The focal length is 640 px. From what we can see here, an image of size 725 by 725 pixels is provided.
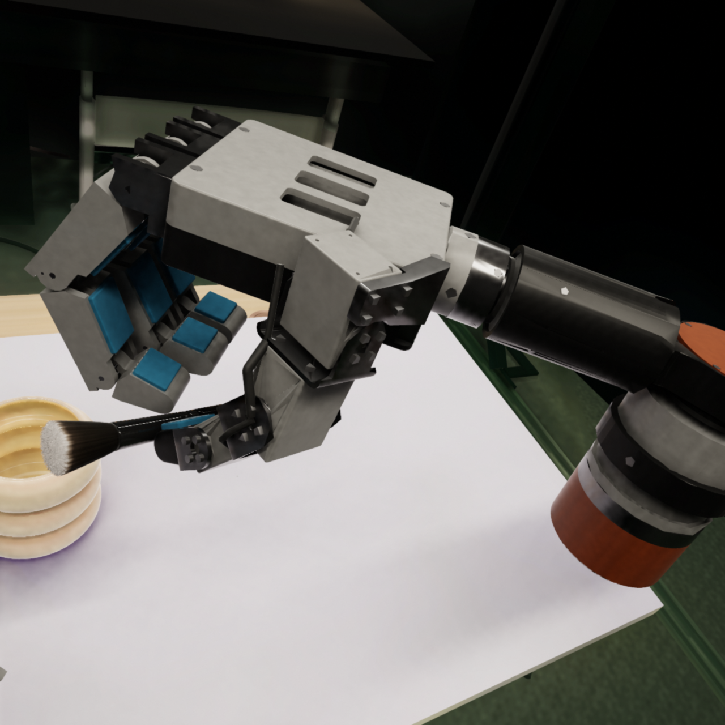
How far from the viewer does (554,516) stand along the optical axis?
1.195ft

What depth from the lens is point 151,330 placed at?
338 mm

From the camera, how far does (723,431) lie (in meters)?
0.292

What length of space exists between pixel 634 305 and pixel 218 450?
19.4 cm

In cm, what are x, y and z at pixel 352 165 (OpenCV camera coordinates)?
(-0.5, -9.8, 31.9)

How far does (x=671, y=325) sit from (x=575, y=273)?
0.158 feet

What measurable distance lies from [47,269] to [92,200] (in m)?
0.044

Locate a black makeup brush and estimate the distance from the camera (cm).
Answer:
(59, 443), 27.2 cm

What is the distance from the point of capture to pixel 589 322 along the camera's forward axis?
282 mm

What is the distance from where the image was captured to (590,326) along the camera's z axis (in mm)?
282

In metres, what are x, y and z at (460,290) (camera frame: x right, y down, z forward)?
(0.044, -0.032, 0.285)

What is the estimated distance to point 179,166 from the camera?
10.31 inches

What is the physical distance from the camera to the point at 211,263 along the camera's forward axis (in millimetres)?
263

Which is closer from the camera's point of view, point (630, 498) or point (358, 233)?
point (358, 233)

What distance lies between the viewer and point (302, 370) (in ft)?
0.766

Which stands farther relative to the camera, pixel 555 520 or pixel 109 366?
pixel 555 520

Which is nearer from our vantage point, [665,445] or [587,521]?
[665,445]

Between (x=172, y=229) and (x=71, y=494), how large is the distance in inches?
12.14
